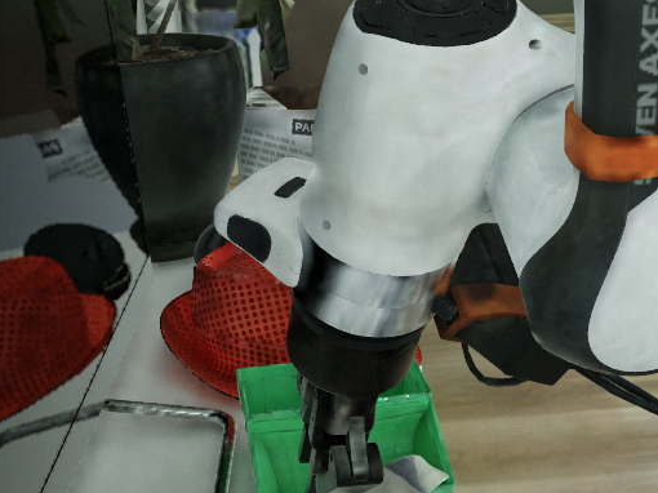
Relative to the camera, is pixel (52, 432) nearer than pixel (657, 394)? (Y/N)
Y
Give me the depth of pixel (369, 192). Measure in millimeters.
485
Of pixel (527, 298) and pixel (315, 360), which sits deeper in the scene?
pixel (315, 360)
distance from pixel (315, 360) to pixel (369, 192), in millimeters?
130
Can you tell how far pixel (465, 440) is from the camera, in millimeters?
1998
